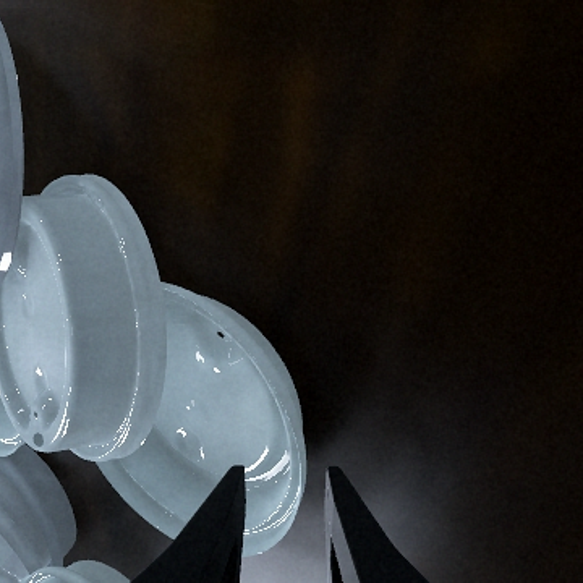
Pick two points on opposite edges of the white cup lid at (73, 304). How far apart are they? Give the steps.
Actual size ≈ 8.7 cm
Opposite edges: (61, 178), (89, 459)
Size in pixels = sqrt((89 - 61)^2 + (459 - 178)^2) = 282 px
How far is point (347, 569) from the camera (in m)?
0.07
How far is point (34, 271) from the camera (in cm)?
11.7
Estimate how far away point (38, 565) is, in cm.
18.8
